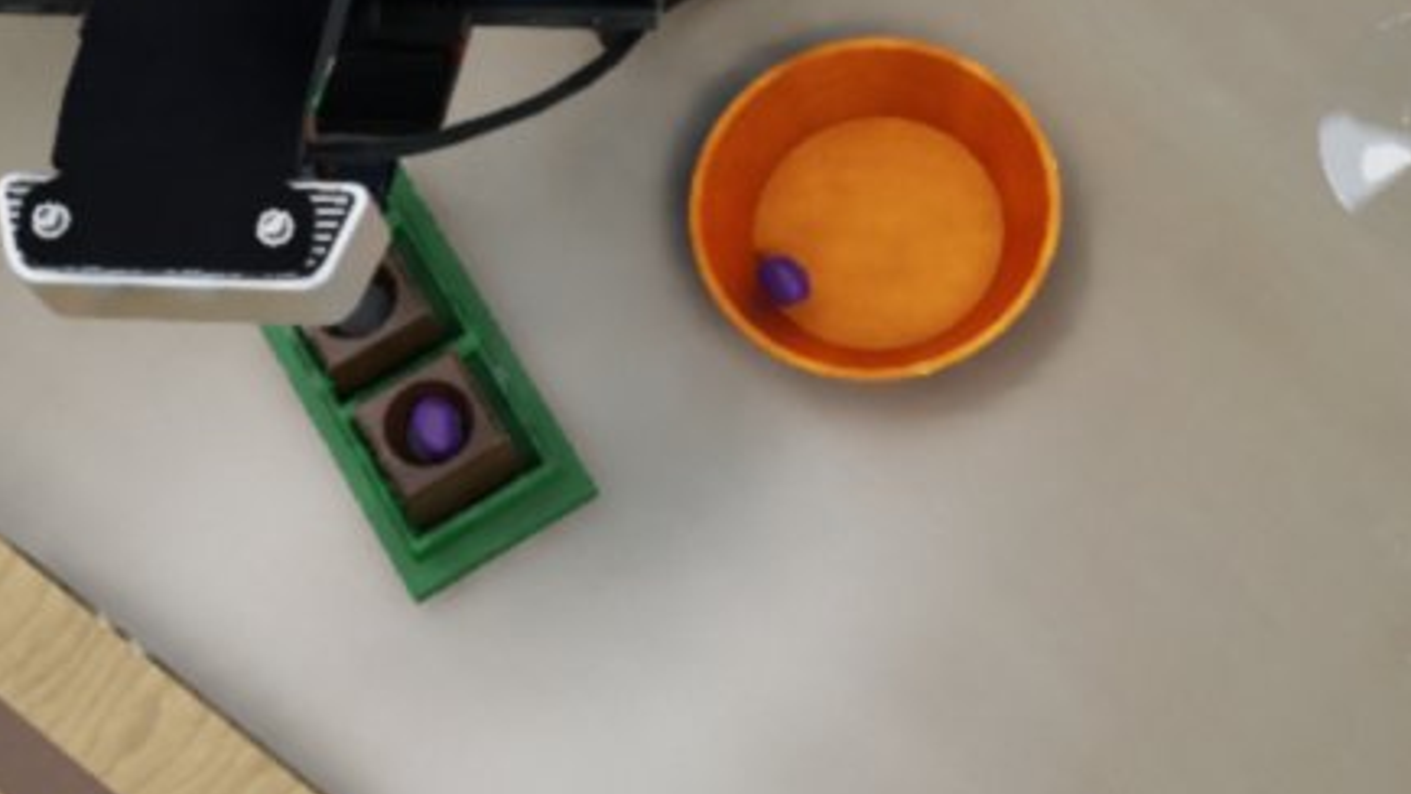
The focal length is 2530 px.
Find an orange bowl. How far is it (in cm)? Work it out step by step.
Pixel: (944, 183)
Endpoints: (690, 209), (1059, 209)
Span in the image = 1059 - 690 = 369 px
Physical span: about 9.5 cm
Depth = focal length * physical span / span in the image = 2530 * 9.5 / 369 = 65.1 cm
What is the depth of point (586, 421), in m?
0.66
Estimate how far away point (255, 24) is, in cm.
51.8
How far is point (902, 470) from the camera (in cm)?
64.9
